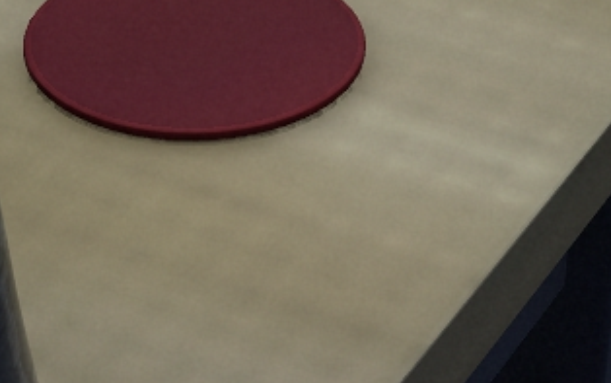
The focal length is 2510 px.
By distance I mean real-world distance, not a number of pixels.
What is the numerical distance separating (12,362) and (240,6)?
0.818 feet

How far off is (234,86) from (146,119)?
2.7 cm

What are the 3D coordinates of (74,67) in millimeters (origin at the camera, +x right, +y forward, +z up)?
(-60, 653, 32)

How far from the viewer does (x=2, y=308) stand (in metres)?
0.442

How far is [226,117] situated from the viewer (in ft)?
2.082

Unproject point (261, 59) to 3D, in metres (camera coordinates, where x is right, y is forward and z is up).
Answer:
(-0.012, 0.658, 0.035)

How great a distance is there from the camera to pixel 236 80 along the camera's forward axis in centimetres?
64.9

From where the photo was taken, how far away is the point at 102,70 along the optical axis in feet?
2.139

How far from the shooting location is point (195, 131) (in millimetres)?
629

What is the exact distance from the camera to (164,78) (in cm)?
64.9

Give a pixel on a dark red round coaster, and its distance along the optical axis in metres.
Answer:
[144, 53], 0.660 metres

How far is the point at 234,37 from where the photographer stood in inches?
26.26

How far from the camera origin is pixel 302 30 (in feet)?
2.201
